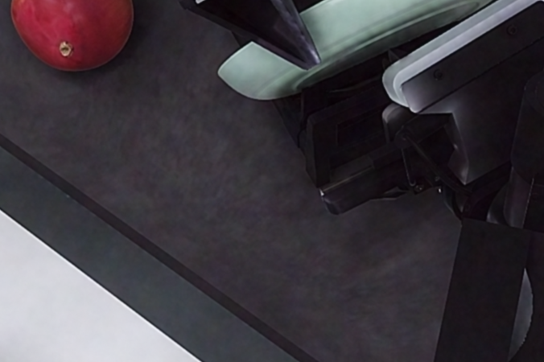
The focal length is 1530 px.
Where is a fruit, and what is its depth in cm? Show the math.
Pixel: (66, 4)
Edge pixels: (11, 13), (133, 13)
Apparent size = 133 - 11 = 122 px
Actual size: about 8.0 cm
Depth = focal length * actual size / apparent size = 1530 * 8.0 / 122 = 100.3 cm
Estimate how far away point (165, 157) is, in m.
1.000
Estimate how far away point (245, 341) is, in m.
1.747
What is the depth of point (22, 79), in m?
1.040
